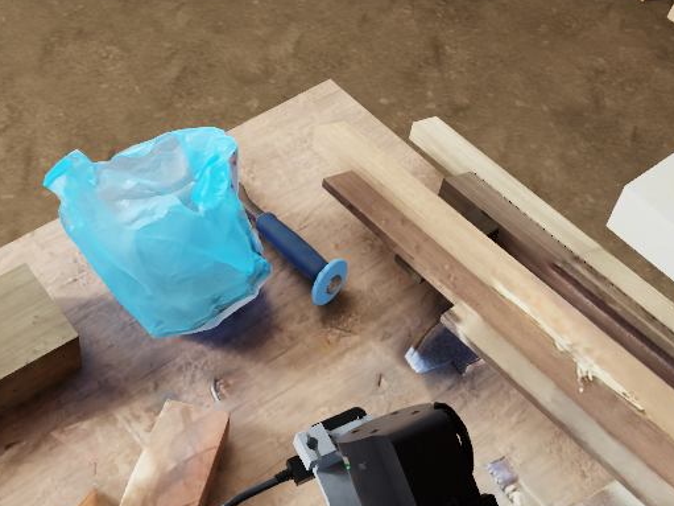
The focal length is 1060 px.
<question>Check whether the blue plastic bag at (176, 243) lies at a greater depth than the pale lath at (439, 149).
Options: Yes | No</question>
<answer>No</answer>
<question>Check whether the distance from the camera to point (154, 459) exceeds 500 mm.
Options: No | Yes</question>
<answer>Yes</answer>
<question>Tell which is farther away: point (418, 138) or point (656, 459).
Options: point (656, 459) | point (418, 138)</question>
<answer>point (418, 138)</answer>
